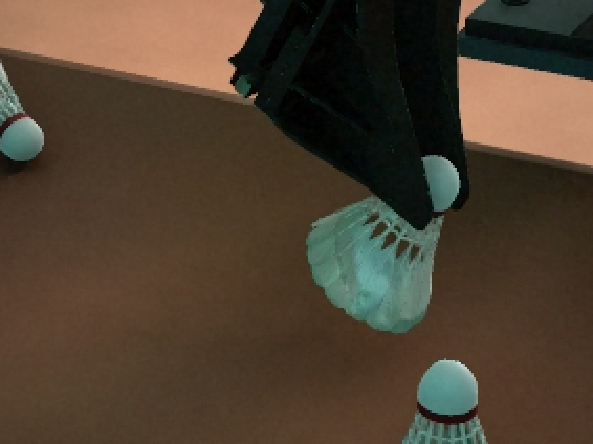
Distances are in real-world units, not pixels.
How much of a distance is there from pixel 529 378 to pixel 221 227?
20.0 cm

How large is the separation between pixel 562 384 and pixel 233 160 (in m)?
0.27

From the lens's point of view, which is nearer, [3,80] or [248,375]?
[248,375]

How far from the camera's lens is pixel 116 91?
115.1cm

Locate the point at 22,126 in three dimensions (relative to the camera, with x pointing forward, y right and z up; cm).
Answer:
(106.0, -14.6, 5.1)

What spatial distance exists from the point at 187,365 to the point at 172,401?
29mm

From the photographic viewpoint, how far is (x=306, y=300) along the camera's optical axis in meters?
0.94

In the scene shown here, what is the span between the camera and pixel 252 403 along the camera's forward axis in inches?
33.84

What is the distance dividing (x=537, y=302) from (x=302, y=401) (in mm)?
136

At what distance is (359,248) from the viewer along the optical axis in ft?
2.77

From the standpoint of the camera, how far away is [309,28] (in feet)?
2.63

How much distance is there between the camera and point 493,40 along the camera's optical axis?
116.5 cm

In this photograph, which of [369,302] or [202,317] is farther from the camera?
[202,317]

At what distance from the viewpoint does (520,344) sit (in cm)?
89.9

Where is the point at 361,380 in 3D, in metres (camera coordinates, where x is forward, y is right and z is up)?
(0.875, 0.028, -0.069)

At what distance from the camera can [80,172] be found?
1.06 meters

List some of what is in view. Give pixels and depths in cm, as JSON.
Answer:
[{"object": "shuttlecock", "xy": [348, 250], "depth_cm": 84.6}]
